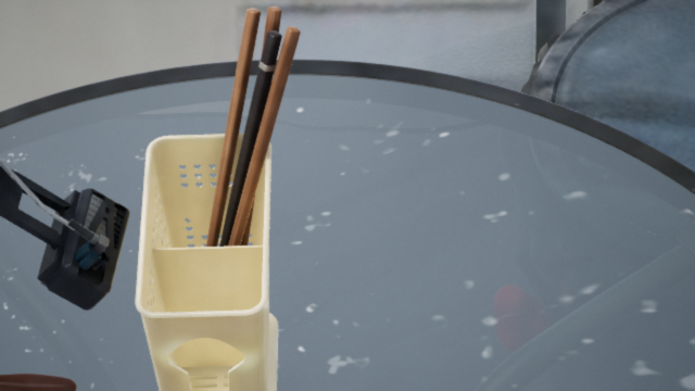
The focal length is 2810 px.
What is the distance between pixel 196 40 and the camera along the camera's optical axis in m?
2.881

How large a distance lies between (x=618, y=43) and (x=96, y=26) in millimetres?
739

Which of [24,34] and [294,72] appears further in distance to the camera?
[24,34]

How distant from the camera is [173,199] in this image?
5.624 ft

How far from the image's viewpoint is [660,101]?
2258 mm

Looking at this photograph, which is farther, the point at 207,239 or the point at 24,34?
the point at 24,34

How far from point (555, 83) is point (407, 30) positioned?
0.565 meters

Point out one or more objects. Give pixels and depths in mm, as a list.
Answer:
- black chopstick [252, 135]: 1660 mm
- brown wooden chopstick [228, 162]: 1678 mm

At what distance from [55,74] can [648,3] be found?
793 mm

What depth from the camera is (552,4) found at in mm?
2868

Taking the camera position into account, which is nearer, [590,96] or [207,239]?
[207,239]

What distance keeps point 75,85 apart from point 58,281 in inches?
50.77

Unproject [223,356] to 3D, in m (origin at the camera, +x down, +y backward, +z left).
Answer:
(0.098, -1.715, 0.076)

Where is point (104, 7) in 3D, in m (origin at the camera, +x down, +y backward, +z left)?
(-0.191, -2.853, 0.246)

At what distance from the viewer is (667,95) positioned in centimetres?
226.2

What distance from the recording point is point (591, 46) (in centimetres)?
231.1

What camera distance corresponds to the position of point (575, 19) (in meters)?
2.638

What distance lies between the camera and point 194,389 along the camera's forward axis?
5.607ft
